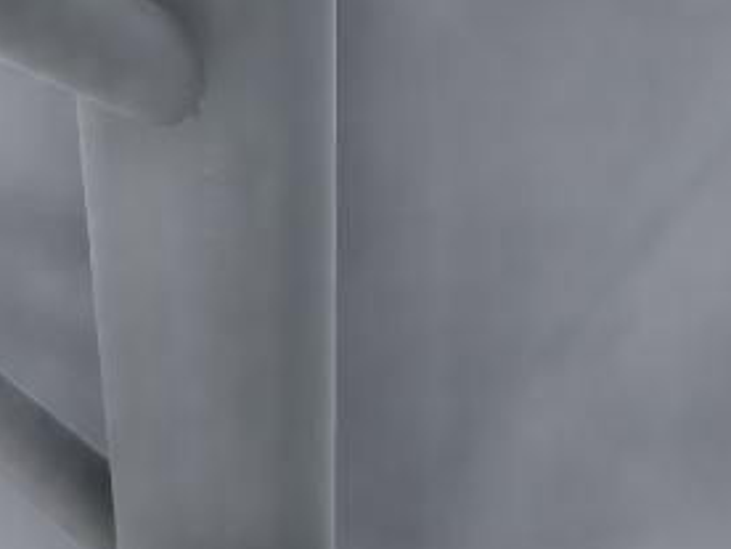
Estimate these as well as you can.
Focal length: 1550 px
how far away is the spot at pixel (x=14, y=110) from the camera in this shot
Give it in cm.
14.4 centimeters
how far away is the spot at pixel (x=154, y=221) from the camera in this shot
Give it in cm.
11.5 centimeters
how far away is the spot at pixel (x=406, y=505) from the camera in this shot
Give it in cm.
17.8 centimeters
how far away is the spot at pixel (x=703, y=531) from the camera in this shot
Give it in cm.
18.2 centimeters
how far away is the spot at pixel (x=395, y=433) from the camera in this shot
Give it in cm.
17.1 centimeters
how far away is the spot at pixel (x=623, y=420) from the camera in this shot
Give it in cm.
17.1 centimeters
